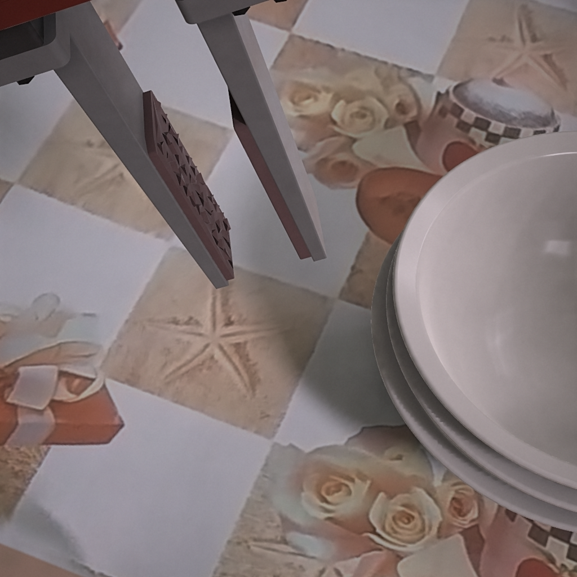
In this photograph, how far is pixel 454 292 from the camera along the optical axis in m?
0.374

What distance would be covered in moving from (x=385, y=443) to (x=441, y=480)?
23mm

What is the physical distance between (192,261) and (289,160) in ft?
0.580

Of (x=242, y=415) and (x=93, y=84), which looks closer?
(x=93, y=84)

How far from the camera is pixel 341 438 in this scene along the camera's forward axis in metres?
0.387

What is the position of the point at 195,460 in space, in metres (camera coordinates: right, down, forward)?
(-0.031, 0.058, 0.380)

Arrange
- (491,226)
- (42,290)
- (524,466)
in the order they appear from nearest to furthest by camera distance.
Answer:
(524,466)
(491,226)
(42,290)

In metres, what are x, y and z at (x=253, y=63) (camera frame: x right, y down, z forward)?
(-0.007, -0.046, 0.232)

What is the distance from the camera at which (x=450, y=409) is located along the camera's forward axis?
31.8 cm

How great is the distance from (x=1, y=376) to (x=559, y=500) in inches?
7.65

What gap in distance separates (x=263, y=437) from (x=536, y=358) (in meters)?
0.095

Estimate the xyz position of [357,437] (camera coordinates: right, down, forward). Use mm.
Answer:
(24, 51, 387)

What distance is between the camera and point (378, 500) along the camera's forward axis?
14.73 inches

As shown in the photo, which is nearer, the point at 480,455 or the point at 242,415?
the point at 480,455

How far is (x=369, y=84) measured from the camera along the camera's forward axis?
488 millimetres

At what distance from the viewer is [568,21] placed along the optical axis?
0.518 metres

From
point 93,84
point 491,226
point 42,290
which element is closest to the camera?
point 93,84

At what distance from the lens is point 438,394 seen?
1.052ft

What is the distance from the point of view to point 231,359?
403mm

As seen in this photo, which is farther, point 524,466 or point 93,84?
point 524,466

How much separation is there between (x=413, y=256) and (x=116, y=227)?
0.135 meters

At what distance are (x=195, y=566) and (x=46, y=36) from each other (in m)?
0.202

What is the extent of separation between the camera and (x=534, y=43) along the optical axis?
1.667 ft
